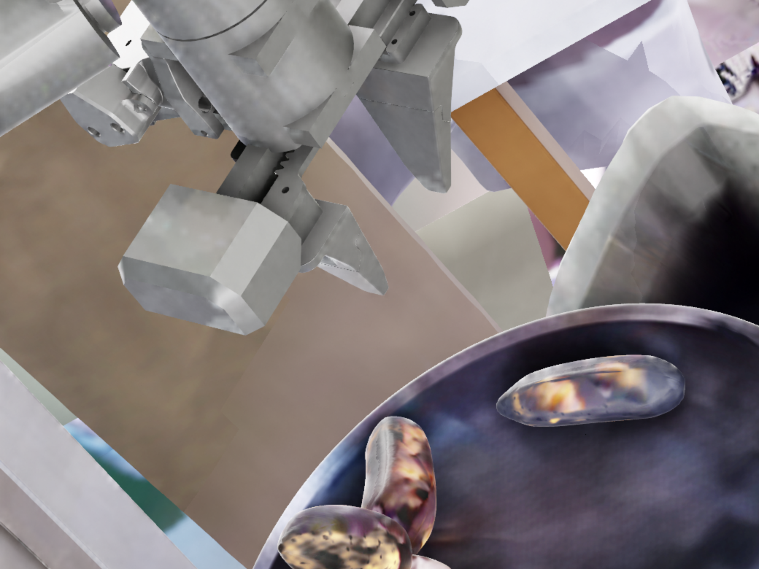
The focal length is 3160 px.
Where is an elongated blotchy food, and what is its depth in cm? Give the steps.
Location: (549, 393)
Endpoints: (587, 358), (593, 423)
Apparent size = sqrt((593 - 587)^2 + (423 - 358)^2) = 65 px
Physical size: about 2.7 cm
Depth = focal length * physical size / apparent size = 3160 * 2.7 / 65 = 131.3 cm
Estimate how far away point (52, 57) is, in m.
1.08
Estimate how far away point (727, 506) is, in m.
1.28
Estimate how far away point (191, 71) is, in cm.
112.7
